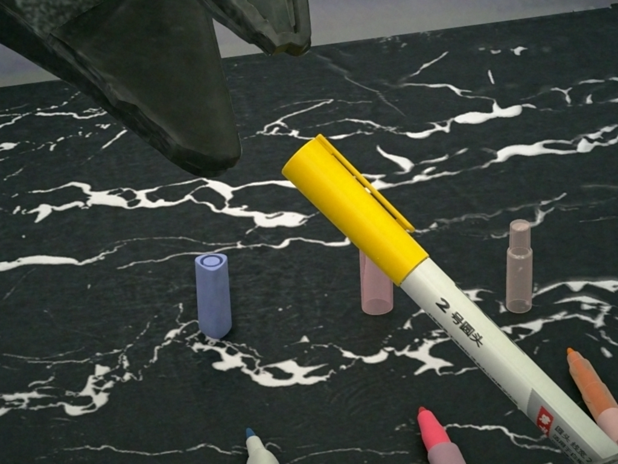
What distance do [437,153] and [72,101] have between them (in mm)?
167

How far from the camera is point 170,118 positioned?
616mm

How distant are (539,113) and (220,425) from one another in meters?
0.255

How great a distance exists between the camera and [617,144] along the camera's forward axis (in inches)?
39.45

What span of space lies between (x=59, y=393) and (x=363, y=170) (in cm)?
19.0

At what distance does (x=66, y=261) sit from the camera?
937mm

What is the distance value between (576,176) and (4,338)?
0.247 meters

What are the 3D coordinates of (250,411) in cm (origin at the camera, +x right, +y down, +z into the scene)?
(-2.1, 6.3, 84.8)

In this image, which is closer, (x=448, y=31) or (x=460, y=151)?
(x=460, y=151)

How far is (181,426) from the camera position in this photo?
842 millimetres

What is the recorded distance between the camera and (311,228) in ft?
3.126

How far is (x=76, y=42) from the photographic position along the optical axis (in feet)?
2.031

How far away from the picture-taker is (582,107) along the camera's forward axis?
1.030 meters

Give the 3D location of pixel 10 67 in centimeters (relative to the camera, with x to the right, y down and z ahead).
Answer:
(-13.3, -7.3, 107.3)

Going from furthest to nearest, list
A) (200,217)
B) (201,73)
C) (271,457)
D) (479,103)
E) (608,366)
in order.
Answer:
(479,103) → (200,217) → (608,366) → (271,457) → (201,73)

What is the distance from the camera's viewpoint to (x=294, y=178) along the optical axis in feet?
1.925

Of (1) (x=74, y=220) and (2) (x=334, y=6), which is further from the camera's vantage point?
(2) (x=334, y=6)
